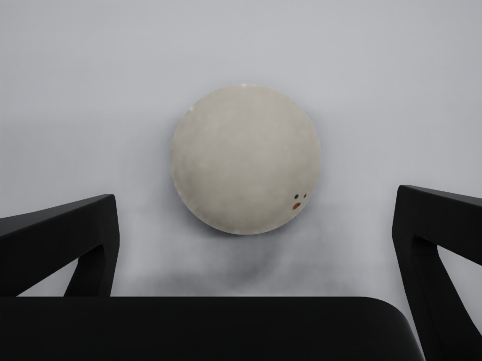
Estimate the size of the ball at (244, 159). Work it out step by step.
Physical span ~ 3.8 cm
Edges: (192, 212), (299, 105)
Span in pixels = sqrt((299 - 192)**2 + (212 - 105)**2) = 151 px
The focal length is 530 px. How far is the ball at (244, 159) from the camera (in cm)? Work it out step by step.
Depth = focal length * physical span / span in pixels = 530 * 3.8 / 151 = 13.3 cm
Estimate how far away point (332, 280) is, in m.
0.150
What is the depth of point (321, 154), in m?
0.166
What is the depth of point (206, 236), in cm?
15.5
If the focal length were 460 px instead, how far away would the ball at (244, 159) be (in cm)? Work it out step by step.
Depth = focal length * physical span / span in pixels = 460 * 3.8 / 151 = 11.6 cm
